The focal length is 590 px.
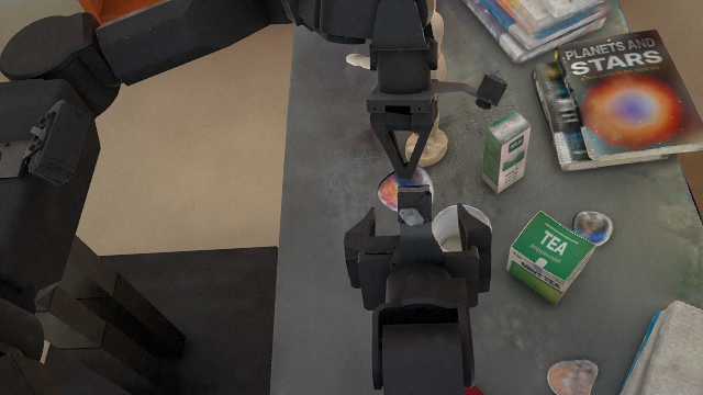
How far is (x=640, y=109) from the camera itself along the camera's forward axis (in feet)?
2.935

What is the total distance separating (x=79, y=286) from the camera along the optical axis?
1.038m

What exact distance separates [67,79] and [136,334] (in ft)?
2.085

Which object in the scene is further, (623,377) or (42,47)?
(42,47)

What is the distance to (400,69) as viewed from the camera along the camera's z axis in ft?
1.944

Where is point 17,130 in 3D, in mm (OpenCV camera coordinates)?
(-401, -81, 706)

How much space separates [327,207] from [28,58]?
46.4 cm

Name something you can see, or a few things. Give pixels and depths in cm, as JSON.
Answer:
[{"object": "blue book", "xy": [509, 21], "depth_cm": 104.7}, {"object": "flat rounded token", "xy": [567, 379], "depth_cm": 74.3}, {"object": "dark book", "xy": [653, 114], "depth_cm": 88.7}, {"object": "green drink carton", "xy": [509, 140], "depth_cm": 80.1}, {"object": "green white box", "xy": [548, 251], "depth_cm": 76.3}]

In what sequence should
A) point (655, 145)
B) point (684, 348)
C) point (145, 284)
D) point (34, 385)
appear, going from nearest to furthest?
point (34, 385)
point (684, 348)
point (655, 145)
point (145, 284)

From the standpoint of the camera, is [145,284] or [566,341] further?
[145,284]

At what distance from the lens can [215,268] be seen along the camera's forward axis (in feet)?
4.861

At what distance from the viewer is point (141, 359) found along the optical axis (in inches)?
45.84

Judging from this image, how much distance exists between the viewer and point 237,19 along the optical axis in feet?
2.741

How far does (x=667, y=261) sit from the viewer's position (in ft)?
2.665

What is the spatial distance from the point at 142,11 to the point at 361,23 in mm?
374

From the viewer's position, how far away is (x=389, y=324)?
471mm

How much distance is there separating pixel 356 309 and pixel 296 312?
87mm

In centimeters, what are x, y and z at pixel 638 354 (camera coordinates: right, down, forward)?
(35.4, 19.4, 72.6)
